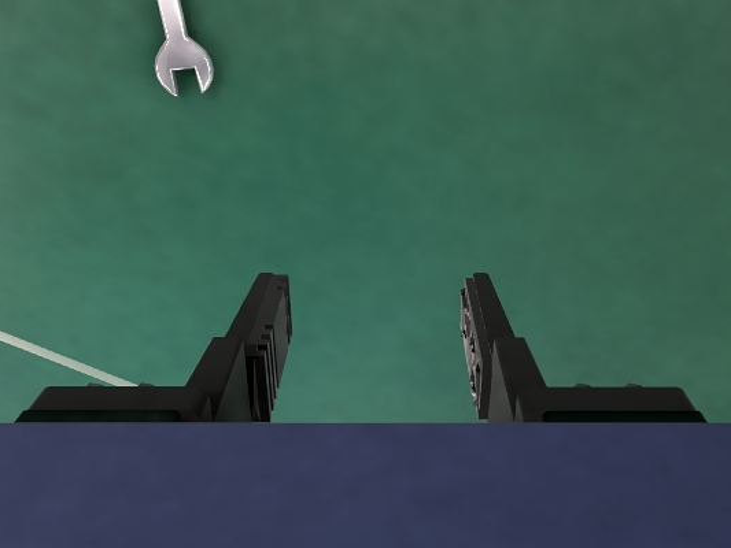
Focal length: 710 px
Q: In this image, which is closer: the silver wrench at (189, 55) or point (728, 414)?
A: the silver wrench at (189, 55)
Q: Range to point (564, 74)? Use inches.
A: about 8.5 in
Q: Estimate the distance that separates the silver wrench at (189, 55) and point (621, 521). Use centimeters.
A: about 18.0 cm
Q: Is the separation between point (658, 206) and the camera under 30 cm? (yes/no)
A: yes
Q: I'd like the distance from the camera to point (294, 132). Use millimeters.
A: about 225 mm
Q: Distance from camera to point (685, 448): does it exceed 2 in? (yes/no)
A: yes
